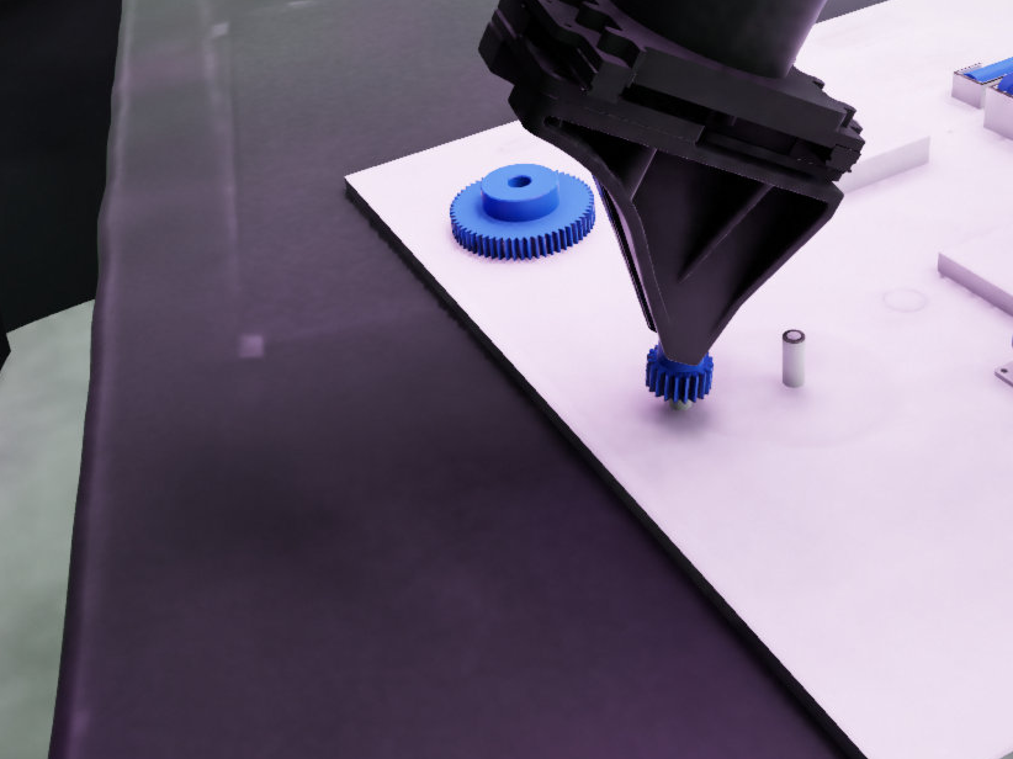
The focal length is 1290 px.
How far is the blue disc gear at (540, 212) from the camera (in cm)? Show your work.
Physical size ≈ 6.2 cm
Endpoints: (450, 212), (595, 212)
Size in the image = 595 - 450 = 145 px
Depth = focal length * physical size / size in the image = 1290 * 6.2 / 145 = 55.2 cm
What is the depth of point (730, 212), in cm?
37.9
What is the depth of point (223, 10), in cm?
86.5
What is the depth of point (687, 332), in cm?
40.9
